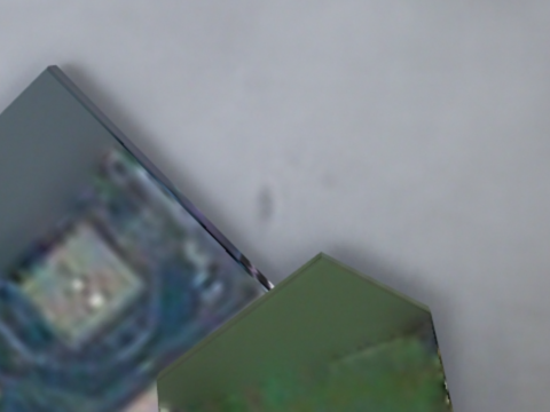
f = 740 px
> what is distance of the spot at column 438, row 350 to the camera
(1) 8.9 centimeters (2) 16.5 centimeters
1
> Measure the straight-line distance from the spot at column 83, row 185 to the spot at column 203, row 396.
3.0 centimeters
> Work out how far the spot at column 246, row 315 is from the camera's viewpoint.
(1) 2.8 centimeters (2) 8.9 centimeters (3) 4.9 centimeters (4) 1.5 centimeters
2
